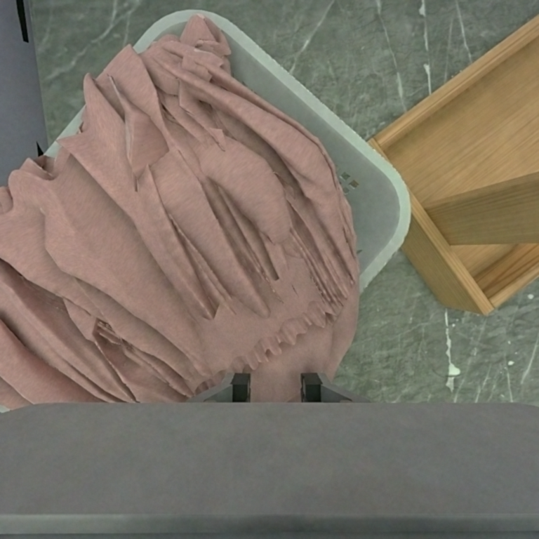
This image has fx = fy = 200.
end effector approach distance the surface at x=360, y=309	14.3 cm.
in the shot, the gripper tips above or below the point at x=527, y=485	Above.
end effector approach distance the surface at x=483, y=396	15.7 cm.
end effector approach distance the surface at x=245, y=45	1.5 cm.
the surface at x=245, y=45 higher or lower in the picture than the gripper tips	Higher.
